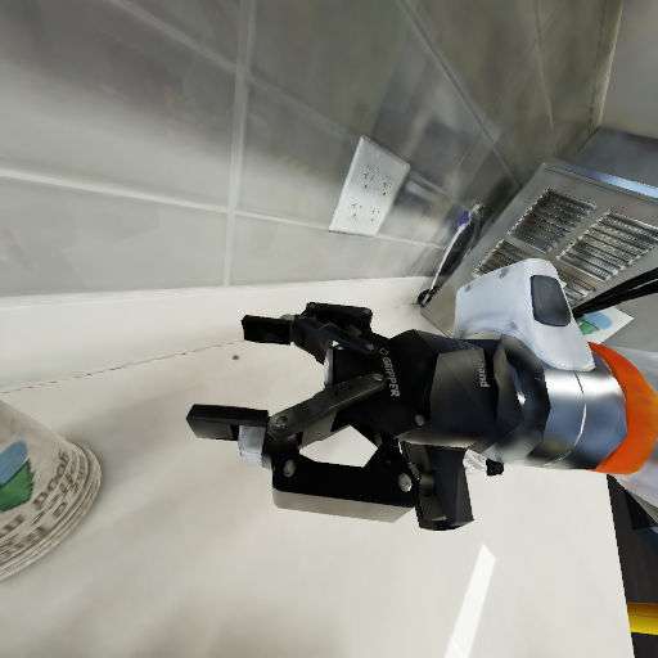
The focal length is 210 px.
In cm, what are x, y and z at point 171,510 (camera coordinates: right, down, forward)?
(-14.8, 17.1, 20.0)

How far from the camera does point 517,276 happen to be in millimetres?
132

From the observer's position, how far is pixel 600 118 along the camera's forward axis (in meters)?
0.64

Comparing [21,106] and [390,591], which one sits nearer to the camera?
[21,106]

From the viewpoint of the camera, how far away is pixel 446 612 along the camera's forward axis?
0.22 metres

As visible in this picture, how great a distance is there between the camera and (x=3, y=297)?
181mm

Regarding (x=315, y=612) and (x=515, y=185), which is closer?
(x=315, y=612)

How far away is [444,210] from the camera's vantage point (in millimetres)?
485

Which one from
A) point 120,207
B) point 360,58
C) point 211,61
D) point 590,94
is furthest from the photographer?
point 590,94

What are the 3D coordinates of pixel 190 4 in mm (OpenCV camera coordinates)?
(-90, -212, 139)

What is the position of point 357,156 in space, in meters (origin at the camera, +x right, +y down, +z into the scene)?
(0.037, -0.221, 0.271)

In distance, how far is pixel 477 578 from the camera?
0.25m

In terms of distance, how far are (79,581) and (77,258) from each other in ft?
0.84

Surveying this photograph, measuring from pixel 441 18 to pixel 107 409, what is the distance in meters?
0.56

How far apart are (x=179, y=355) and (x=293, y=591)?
0.980 feet

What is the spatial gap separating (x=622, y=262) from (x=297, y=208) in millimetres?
625

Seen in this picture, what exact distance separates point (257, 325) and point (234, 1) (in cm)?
22.5

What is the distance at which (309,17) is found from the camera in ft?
0.56

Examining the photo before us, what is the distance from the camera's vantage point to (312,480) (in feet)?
0.27

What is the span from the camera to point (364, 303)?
1.838 feet

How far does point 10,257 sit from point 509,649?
58.0cm

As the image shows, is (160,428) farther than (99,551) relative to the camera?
Yes

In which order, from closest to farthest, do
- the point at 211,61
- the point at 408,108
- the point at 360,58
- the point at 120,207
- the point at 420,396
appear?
the point at 420,396 → the point at 211,61 → the point at 120,207 → the point at 360,58 → the point at 408,108
